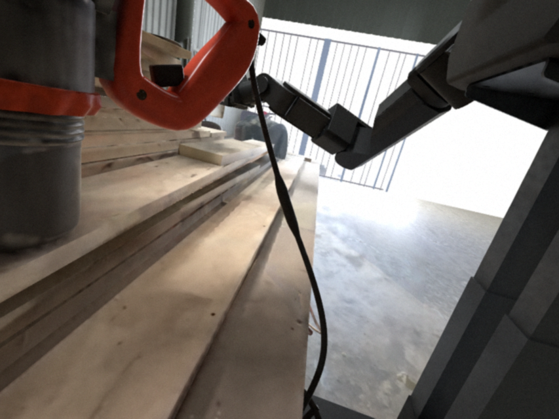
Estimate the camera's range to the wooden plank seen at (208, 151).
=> The depth is 57.0 cm.
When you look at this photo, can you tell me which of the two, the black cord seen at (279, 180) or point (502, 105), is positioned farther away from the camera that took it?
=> That would be point (502, 105).
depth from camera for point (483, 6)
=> Its depth is about 34.8 cm.
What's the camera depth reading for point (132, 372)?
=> Maybe 18.5 cm.
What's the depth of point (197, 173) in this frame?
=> Approximately 47.4 cm.
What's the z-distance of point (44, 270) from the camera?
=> Close to 18.7 cm.
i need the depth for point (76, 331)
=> Approximately 20.9 cm.
